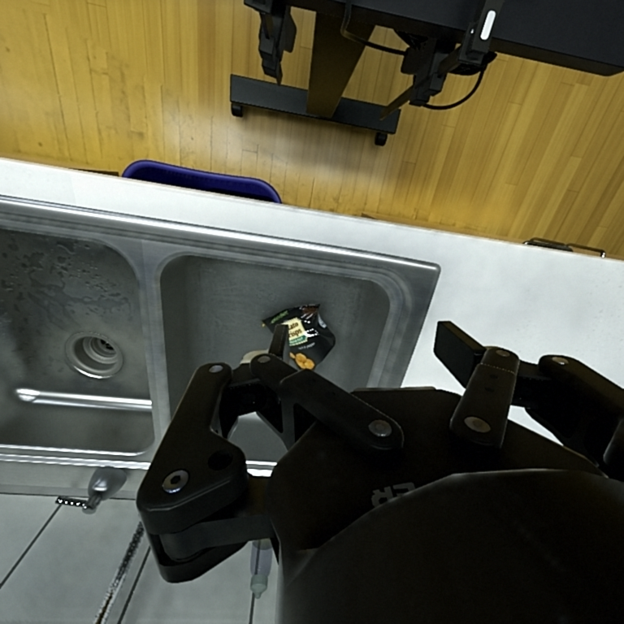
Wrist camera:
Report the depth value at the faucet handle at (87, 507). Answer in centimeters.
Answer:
47.6 centimeters.
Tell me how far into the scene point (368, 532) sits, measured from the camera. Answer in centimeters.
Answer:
3.7 centimeters.
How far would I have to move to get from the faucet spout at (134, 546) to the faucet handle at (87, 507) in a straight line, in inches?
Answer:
4.6 inches.
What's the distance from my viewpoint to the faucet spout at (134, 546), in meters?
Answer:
0.443 meters.
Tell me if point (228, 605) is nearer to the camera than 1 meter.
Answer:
Yes.
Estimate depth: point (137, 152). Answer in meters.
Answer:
1.048 meters.
